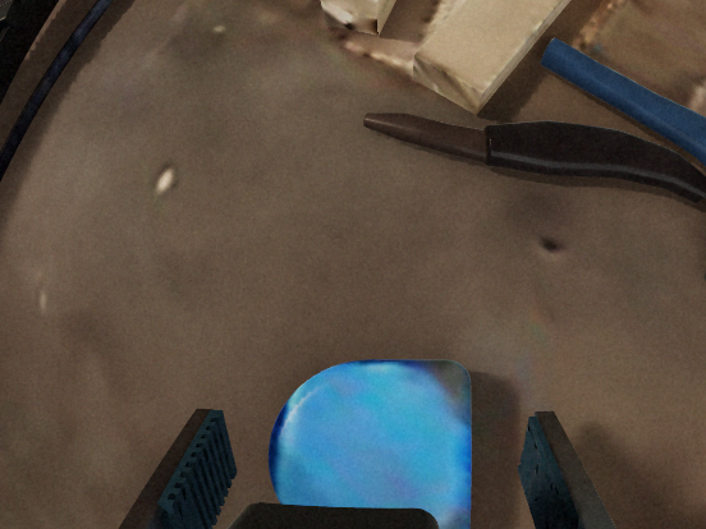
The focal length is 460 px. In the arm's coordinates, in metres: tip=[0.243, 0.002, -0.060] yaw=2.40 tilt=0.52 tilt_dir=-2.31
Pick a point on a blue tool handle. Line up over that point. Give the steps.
Blue tool handle: at (704, 143)
Where the gripper would land: (373, 445)
Error right in the image ≈ 0.148 m
Error up in the image ≈ 0.122 m
Image right, in the arm's axes = (cos(yaw), sin(yaw)) = (cos(2.40), sin(2.40)) = (-0.737, 0.675)
Image up, in the arm's axes = (-sin(yaw), cos(yaw)) = (-0.675, -0.737)
Move = error right * image right + error up * image up = 0.148 * (-0.737, 0.675) + 0.122 * (-0.675, -0.737) = (-0.191, 0.010) m
Goal = tip + move = (0.243, 0.002) + (-0.191, 0.010) = (0.052, 0.012) m
Length of the move = sqrt((-0.191)^2 + 0.010^2) = 0.191 m
Lined up already (within 0.02 m)? 0.191 >= 0.02, so no
